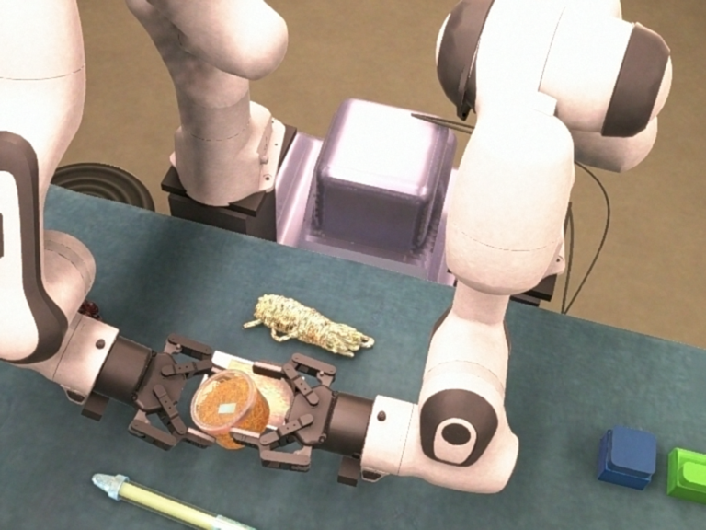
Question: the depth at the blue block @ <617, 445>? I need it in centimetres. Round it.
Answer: 117 cm

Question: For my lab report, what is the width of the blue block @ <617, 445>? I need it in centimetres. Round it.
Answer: 8 cm

